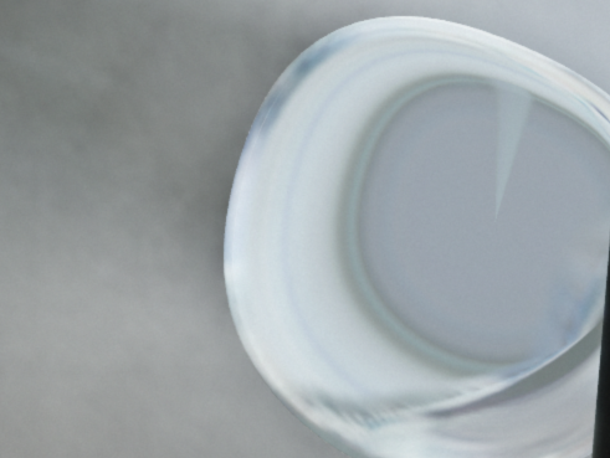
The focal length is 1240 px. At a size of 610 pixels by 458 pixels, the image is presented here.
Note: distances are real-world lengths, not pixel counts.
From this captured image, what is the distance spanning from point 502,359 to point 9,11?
8.7 cm

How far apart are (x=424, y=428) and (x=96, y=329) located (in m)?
0.06

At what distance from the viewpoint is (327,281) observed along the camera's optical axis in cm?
15.2

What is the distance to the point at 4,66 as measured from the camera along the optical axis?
7.22 inches

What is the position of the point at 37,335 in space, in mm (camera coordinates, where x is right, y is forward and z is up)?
(-39, 185, -15)

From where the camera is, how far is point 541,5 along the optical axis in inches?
6.39

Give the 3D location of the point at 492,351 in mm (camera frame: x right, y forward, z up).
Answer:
(25, 163, -16)

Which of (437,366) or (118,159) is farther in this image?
(118,159)

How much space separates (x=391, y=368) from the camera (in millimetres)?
149

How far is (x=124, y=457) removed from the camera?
0.601 ft

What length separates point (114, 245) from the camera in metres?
0.18

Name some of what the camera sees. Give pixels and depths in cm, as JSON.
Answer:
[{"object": "small cup", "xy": [347, 216], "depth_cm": 16.0}]

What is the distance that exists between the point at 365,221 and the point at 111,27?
0.05m

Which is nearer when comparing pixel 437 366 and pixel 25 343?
pixel 437 366

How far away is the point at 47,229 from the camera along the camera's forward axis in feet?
0.60

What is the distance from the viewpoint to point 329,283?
0.499ft

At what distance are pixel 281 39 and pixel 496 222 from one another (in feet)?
0.13
